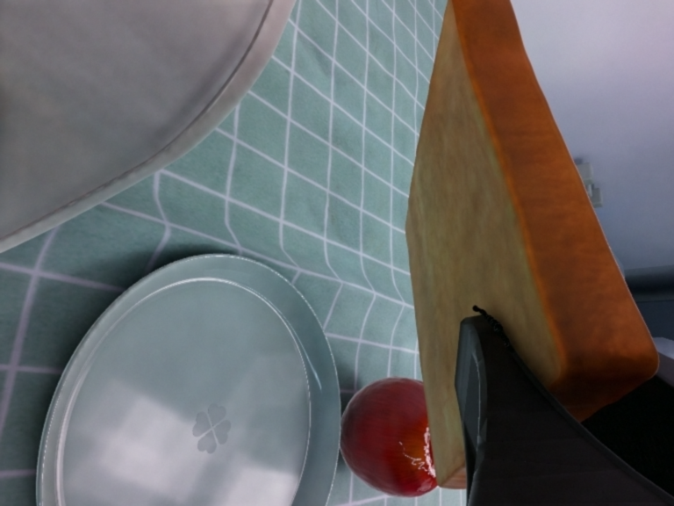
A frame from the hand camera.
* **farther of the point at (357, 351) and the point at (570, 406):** point at (357, 351)
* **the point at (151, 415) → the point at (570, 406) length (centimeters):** 19.7
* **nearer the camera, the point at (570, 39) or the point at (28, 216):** point at (28, 216)
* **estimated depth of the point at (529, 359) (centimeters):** 8.9
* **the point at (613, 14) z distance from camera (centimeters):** 68.0
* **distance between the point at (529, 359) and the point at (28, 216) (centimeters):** 10.9
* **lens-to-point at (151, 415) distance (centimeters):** 22.9
